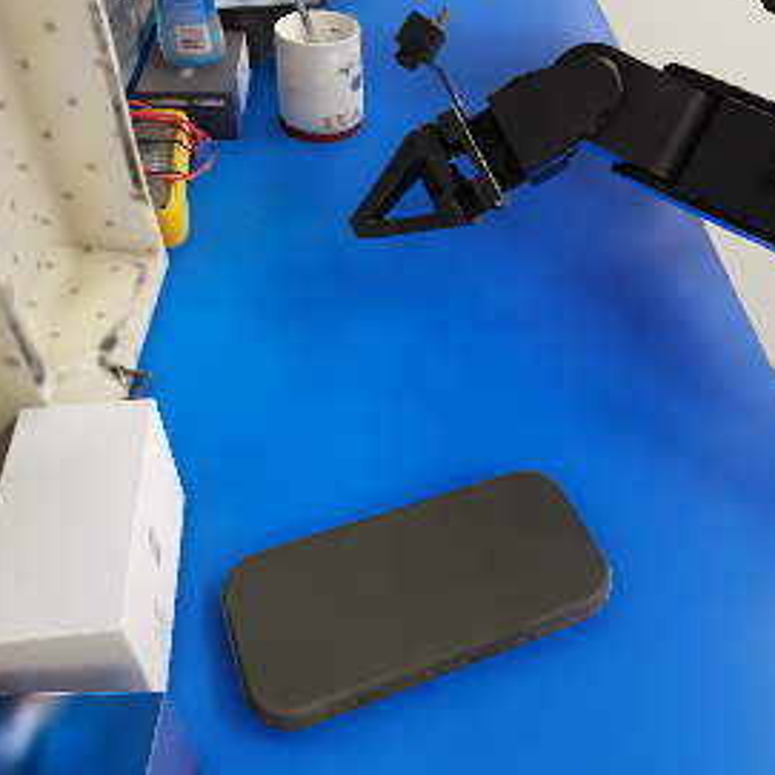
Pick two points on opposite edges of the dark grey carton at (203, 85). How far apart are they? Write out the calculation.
Real size: about 11.0 cm
Endpoints: (137, 85), (248, 85)
Size in pixels = 248 - 137 = 111 px
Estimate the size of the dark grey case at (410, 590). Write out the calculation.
Real size: about 20.9 cm
Endpoints: (234, 658), (586, 523)
Size in pixels = sqrt((586 - 234)^2 + (658 - 523)^2) = 377 px
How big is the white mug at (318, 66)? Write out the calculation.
Real size: about 12.2 cm
Endpoints: (318, 11), (318, 134)
Size in pixels = 134 - 11 = 123 px
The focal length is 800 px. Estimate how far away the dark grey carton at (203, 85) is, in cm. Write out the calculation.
Depth = focal length * real size / size in pixels = 800 * 11.0 / 111 = 79.3 cm
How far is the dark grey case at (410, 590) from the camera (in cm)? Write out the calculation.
Depth = focal length * real size / size in pixels = 800 * 20.9 / 377 = 44.4 cm
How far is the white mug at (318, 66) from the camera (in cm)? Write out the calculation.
Depth = focal length * real size / size in pixels = 800 * 12.2 / 123 = 79.3 cm
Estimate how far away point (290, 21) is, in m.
0.79
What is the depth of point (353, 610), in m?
0.43
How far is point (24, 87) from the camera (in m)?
0.54
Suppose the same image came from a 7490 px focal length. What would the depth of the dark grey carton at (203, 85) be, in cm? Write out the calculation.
Depth = focal length * real size / size in pixels = 7490 * 11.0 / 111 = 742.3 cm
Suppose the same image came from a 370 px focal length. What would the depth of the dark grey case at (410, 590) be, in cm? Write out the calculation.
Depth = focal length * real size / size in pixels = 370 * 20.9 / 377 = 20.5 cm
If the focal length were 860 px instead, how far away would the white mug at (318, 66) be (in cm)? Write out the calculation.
Depth = focal length * real size / size in pixels = 860 * 12.2 / 123 = 85.3 cm
